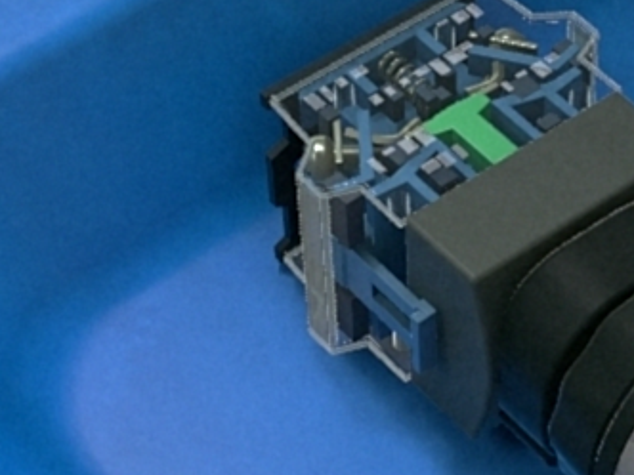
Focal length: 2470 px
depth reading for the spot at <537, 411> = 251 mm.
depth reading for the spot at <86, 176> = 280 mm.
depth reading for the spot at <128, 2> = 280 mm.
